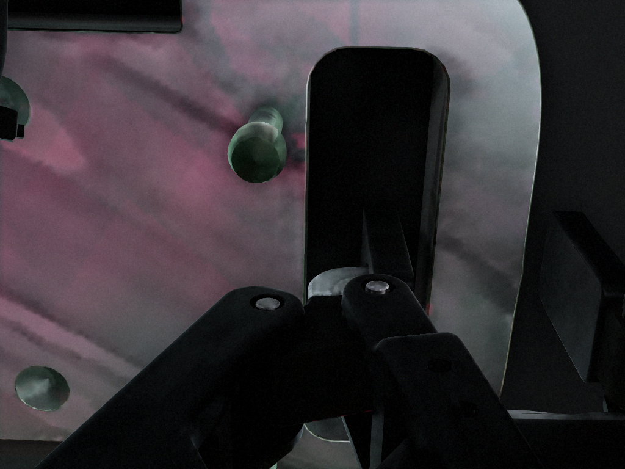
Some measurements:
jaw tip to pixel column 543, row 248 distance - 1.1 in
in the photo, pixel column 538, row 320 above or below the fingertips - below
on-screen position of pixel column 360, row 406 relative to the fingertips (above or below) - below
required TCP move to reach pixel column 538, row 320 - right: 0.9 in, down: 1.1 in, forward: 0.6 in
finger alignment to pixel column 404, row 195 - left: 0.5 in, up: 0.2 in
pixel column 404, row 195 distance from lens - 7.2 in
